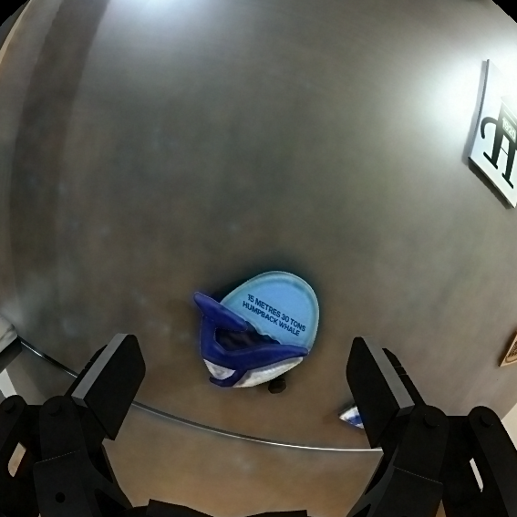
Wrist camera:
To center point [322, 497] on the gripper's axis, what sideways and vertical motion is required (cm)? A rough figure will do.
Right 10 cm; down 34 cm

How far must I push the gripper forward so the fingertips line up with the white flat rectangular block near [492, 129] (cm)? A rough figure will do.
~3 cm

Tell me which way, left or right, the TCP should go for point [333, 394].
Right

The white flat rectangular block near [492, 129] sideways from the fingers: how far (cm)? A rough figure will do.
Right 14 cm

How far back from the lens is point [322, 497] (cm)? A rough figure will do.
~25 cm

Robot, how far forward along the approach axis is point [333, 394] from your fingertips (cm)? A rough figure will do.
~3 cm

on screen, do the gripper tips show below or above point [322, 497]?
Above

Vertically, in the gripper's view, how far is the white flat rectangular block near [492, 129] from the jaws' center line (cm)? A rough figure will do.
Up 11 cm

